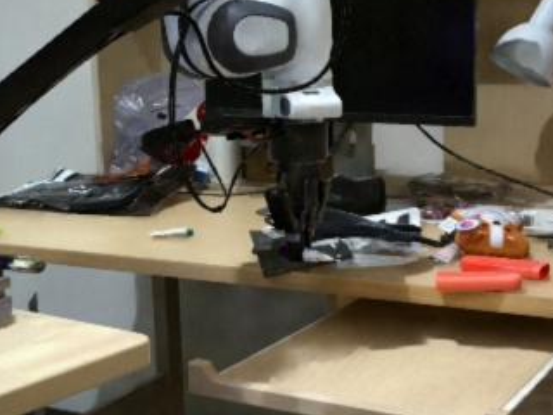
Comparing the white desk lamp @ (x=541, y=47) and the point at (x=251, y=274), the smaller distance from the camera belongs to the point at (x=251, y=274).
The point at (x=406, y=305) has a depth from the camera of 1.54 metres.
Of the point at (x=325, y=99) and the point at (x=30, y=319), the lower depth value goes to the point at (x=30, y=319).
